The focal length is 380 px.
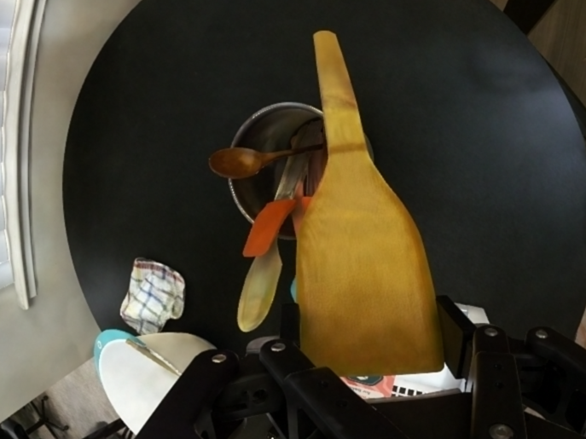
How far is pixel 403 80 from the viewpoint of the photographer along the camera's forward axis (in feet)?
1.551

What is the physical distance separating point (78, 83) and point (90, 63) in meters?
0.056

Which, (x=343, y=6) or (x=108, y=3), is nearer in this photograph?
(x=343, y=6)

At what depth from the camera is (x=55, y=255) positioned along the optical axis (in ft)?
2.827

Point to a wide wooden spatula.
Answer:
(380,317)

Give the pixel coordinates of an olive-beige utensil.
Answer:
(259, 271)

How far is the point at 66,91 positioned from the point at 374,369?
0.898 m

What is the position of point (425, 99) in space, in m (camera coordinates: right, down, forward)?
(0.174, -0.162, 0.468)

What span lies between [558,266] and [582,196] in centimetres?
10.5

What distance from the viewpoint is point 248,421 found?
73.1cm

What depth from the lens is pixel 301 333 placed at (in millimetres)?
148

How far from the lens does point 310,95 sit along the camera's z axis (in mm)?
525

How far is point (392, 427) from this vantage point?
0.069m

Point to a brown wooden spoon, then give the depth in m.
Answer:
[246,158], 0.413 m

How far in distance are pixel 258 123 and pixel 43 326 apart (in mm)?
888

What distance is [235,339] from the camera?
683mm

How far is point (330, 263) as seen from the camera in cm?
16.6

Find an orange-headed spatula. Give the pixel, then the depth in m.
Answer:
[261, 239], 0.357 m

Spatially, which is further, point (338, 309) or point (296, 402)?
point (338, 309)

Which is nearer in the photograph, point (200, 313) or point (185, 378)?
point (185, 378)

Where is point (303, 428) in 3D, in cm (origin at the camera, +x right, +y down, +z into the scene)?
(0.2, 5.5, 8.9)
